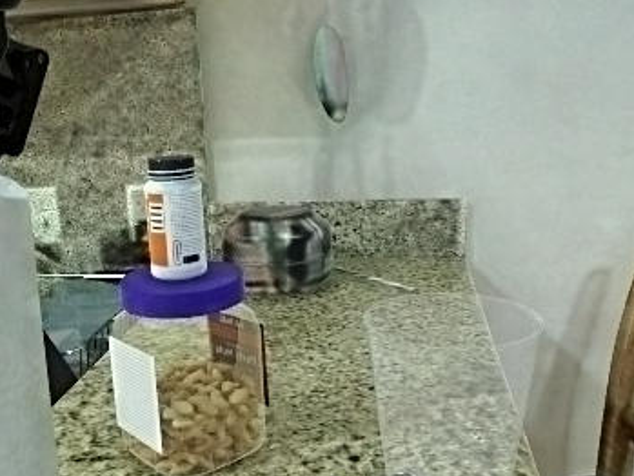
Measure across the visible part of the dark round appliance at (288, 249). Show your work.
Actual span ≈ 17.8 cm
Endpoints: (221, 249), (332, 249)
Span in pixels = 332 - 221 = 111 px
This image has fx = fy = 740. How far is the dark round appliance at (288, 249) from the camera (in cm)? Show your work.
Distance from the camera = focal length * actual span / span in pixels = 740 * 17.8 / 111 = 118.7 cm
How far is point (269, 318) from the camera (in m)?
1.076
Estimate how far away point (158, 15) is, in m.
1.337
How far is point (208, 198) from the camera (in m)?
1.410
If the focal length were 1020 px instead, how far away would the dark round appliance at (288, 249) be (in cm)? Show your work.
Distance from the camera = focal length * actual span / span in pixels = 1020 * 17.8 / 111 = 163.6 cm
